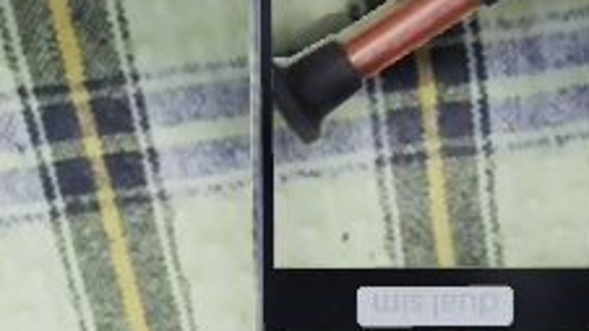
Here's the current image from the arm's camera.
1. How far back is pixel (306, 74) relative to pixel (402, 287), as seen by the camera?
Around 38 mm.
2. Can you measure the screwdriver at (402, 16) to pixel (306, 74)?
Around 21 mm.
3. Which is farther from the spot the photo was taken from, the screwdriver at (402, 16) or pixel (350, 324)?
The screwdriver at (402, 16).
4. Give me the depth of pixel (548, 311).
Around 96 mm.
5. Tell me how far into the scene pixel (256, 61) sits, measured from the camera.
Around 100 mm.
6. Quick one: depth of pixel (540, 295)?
Around 96 mm.
